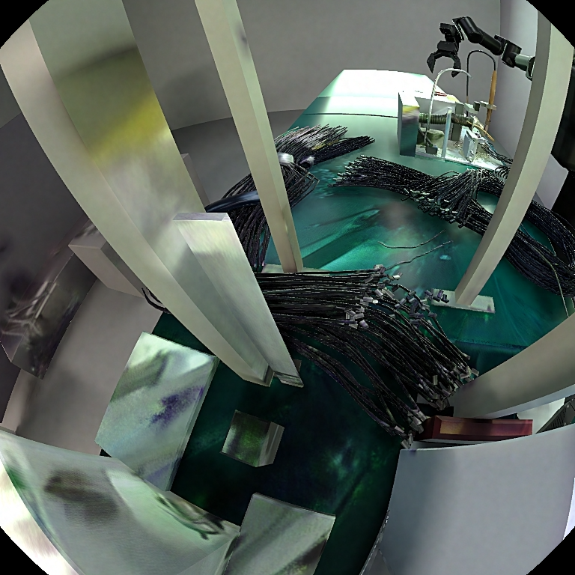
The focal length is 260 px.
The real-world distance between the loose black cables at x=317, y=286 and point x=141, y=90 is approximately 36.7 cm.
The picture puts the loose black cables at x=317, y=286 at a depth of 42.0 cm.
The estimated depth of point x=141, y=90 from the camera is 8.8 cm.
Point x=442, y=205 has a depth from the camera of 48.2 cm.
